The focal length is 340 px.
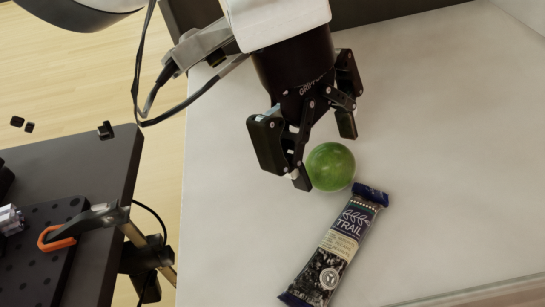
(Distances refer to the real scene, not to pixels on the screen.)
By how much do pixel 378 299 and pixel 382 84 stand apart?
0.339 metres

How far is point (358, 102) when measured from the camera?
0.521m

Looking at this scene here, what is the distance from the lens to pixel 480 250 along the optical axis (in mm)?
338

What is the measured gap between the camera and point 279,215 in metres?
0.404

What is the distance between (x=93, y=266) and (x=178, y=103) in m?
1.839

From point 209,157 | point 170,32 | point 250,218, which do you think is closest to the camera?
point 250,218

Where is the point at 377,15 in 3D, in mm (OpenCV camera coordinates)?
(207, -270, 672)

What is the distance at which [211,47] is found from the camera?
32.1 cm

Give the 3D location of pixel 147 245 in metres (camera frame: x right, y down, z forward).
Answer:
(-0.153, 0.112, 0.419)

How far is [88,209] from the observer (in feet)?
1.391

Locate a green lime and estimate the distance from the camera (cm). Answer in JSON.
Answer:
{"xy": [322, 168], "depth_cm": 37.7}

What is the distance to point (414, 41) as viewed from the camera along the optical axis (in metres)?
0.612

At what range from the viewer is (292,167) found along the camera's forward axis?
331 mm

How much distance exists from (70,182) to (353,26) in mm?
565

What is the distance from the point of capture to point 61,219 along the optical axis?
405 mm

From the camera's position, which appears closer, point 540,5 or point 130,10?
point 130,10

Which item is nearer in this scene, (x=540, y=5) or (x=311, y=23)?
(x=311, y=23)

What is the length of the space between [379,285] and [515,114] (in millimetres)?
309
